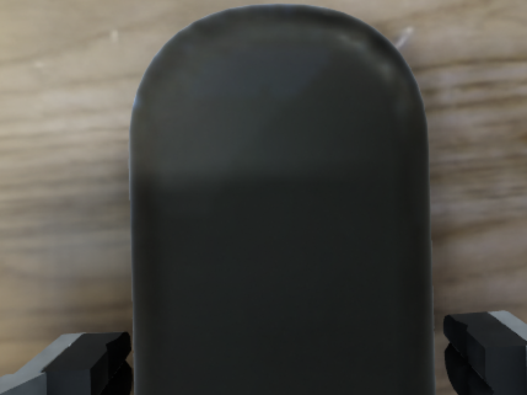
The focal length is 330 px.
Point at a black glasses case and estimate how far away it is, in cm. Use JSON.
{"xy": [261, 129], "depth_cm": 6.2}
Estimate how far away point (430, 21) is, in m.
0.10
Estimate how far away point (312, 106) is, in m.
0.06
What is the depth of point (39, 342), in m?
0.10
